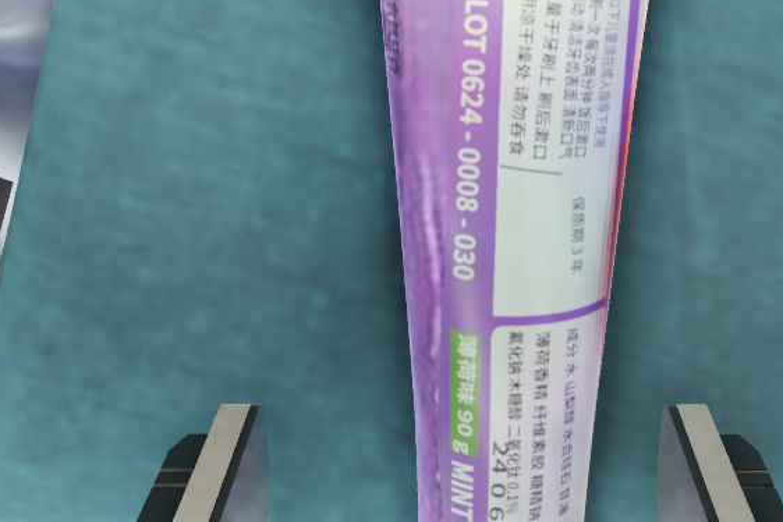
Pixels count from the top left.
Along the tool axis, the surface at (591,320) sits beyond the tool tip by ten millimetres.
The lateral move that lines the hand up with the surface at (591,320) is twenty-two millimetres right.
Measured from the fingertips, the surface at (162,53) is eighty-eight millimetres away.
